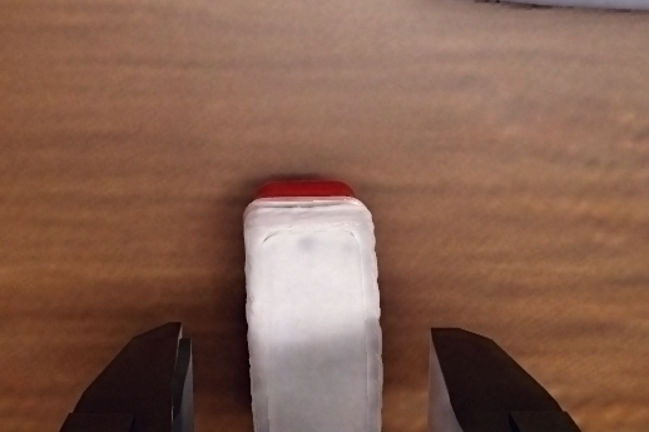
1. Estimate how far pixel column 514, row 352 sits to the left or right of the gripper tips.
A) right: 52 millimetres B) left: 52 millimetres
A
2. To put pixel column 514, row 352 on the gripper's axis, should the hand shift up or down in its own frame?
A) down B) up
A
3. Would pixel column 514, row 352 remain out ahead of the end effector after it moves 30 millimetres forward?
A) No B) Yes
B
